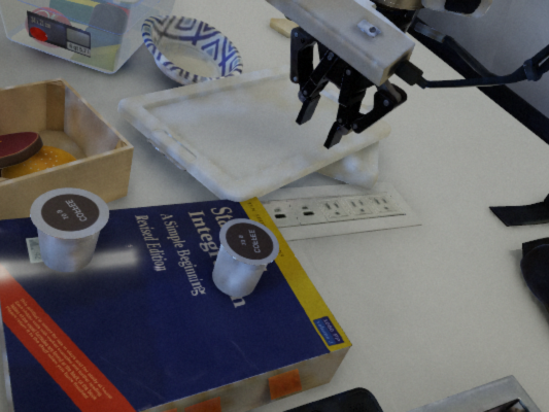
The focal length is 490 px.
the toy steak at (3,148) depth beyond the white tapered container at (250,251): 0.087 metres
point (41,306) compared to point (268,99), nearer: Point (41,306)
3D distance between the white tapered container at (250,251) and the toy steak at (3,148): 0.269 metres
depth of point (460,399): 0.441 metres
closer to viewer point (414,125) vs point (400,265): Point (400,265)
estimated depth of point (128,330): 0.339 metres
